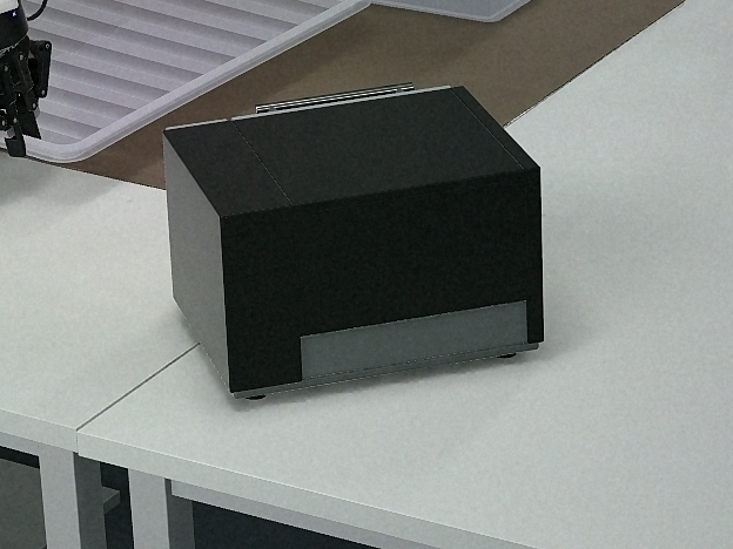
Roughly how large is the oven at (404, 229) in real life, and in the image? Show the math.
Physical span ≈ 35.1 cm
Endpoints: (171, 264), (541, 210)
Apparent span = √((541 - 171)² + (264 - 210)²) = 374 px
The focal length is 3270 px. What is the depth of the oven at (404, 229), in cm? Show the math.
Depth = focal length · physical span / apparent span = 3270 · 35.1 / 374 = 306.9 cm
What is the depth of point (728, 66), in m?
3.599
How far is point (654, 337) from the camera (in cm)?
298.1
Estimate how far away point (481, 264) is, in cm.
290.3
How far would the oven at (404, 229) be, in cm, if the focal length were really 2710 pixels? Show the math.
Depth = focal length · physical span / apparent span = 2710 · 35.1 / 374 = 254.3 cm
